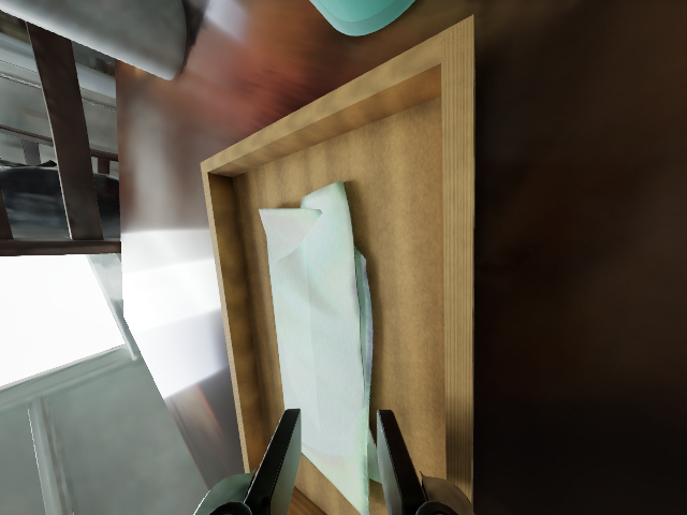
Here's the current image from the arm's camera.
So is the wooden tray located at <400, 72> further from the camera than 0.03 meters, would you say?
yes
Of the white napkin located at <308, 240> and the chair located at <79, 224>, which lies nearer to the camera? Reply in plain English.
Of the white napkin located at <308, 240> and the chair located at <79, 224>, the camera is closer to the white napkin.
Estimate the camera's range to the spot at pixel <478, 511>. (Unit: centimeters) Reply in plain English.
Seen from the camera, the spot at pixel <478, 511> lies at a depth of 9.6 centimeters.
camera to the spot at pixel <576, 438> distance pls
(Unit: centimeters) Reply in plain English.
In this image, the depth of the spot at pixel <576, 438> is roughly 7.4 centimeters.
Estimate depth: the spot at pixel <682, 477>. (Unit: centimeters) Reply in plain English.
In this image, the depth of the spot at pixel <682, 477> is roughly 6.2 centimeters.
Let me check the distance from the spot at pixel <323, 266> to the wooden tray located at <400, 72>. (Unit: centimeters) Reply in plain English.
Taking depth into account, the spot at pixel <323, 266> and the wooden tray located at <400, 72> are 8.3 centimeters apart.
